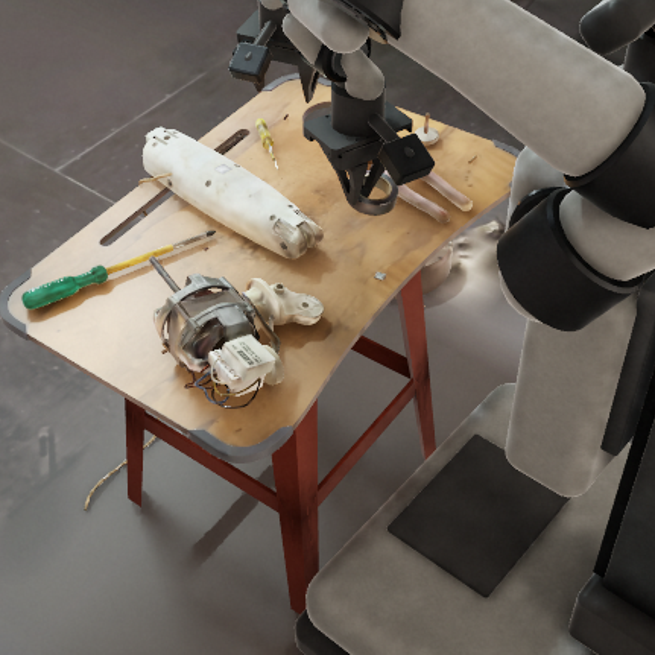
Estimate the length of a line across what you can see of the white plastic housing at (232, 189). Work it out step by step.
True span: about 7.1 cm
Edge pixels: (215, 218), (245, 169)
Apparent span = sqrt((245 - 215)^2 + (218 - 169)^2) = 57 px
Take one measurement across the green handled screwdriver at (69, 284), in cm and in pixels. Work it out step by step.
True span: about 10.2 cm
Edge pixels: (22, 302), (106, 271)
Apparent span = sqrt((106 - 22)^2 + (302 - 271)^2) = 90 px
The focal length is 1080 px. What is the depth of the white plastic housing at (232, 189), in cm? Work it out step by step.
Distance from the camera = focal length * true span / apparent span = 1080 * 7.1 / 57 = 134.5 cm
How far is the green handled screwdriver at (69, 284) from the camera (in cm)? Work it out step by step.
Distance from the camera = focal length * true span / apparent span = 1080 * 10.2 / 90 = 122.4 cm
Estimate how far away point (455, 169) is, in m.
1.367
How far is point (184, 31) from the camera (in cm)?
265.7
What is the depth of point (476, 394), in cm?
176.1
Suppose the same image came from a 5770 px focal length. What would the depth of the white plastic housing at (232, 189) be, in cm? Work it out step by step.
Distance from the camera = focal length * true span / apparent span = 5770 * 7.1 / 57 = 718.7 cm
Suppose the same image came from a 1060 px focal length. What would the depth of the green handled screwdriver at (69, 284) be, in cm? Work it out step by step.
Distance from the camera = focal length * true span / apparent span = 1060 * 10.2 / 90 = 120.1 cm
